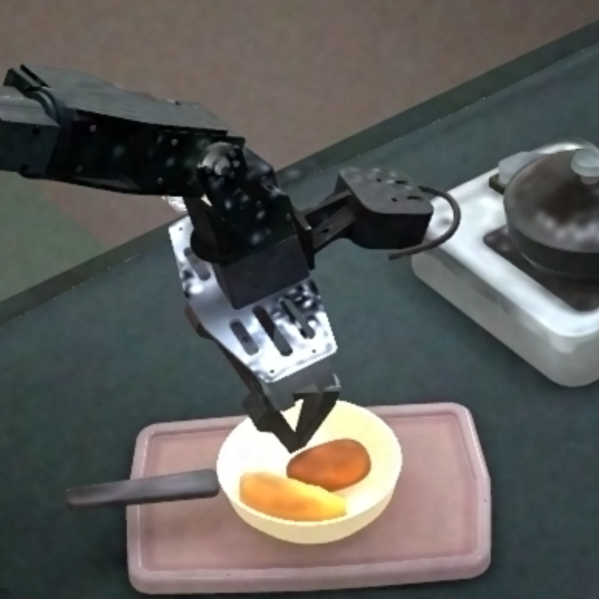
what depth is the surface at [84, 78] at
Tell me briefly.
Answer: It's roughly 3.9 feet from the lens.
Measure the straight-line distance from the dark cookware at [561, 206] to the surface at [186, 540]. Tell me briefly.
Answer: Around 1.1 feet, point to point.
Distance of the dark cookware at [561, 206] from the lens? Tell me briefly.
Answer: That's 4.9 feet.
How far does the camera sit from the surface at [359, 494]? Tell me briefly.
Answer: It's roughly 4.6 feet from the lens.
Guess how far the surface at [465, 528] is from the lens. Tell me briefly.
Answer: 4.6 feet.
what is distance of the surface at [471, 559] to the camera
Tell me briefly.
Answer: The camera is 4.5 feet from the surface at [471, 559].
